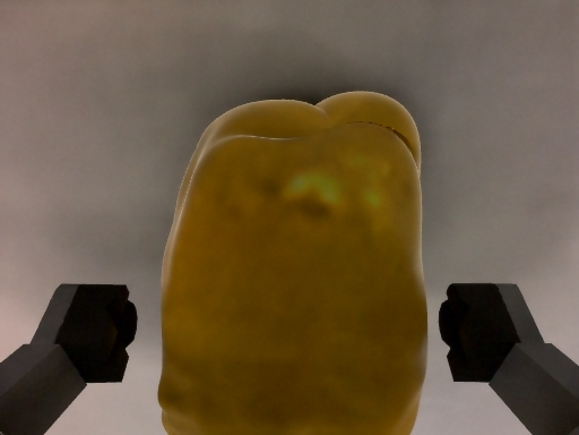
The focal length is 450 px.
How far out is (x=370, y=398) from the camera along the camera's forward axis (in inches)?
3.85

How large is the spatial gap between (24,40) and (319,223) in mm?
86

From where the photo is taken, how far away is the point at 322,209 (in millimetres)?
78

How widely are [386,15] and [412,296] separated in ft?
0.211

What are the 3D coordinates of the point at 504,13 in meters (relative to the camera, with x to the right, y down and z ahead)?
(0.050, -0.047, 0.104)

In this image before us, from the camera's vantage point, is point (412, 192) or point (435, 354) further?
point (435, 354)

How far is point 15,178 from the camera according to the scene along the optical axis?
0.444 ft

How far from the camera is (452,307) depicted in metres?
0.105

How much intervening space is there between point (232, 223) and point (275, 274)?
0.49 inches

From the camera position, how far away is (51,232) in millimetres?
151

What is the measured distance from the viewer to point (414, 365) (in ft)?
0.327

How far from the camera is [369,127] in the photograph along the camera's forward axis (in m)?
0.089

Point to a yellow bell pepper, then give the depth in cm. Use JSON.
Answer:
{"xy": [279, 298], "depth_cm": 8.6}

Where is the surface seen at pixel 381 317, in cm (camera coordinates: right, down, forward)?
(1.8, 2.0, 8.7)

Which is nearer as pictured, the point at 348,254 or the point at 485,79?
the point at 348,254

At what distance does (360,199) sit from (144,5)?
0.223 ft

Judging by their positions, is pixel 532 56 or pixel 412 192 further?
pixel 532 56

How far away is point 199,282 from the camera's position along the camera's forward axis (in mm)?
87
